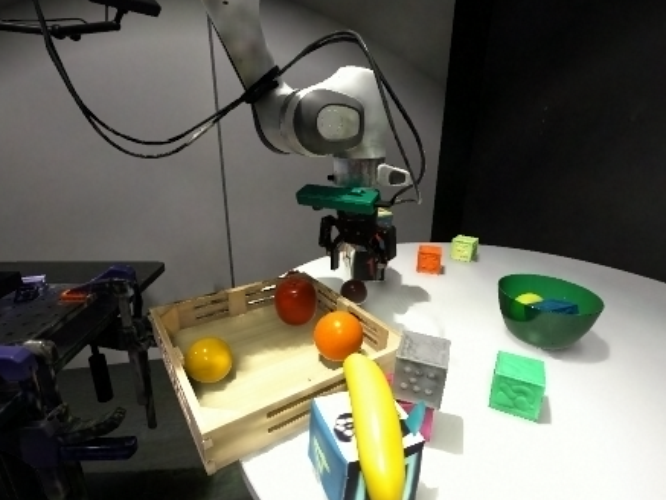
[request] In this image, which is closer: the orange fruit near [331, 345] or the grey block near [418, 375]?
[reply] grey block
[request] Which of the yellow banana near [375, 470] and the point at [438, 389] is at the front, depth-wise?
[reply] yellow banana near [375, 470]
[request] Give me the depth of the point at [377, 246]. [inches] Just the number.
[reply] 25.5
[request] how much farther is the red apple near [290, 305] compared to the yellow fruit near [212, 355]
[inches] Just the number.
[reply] 4.8
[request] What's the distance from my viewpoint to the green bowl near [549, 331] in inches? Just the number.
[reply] 20.6
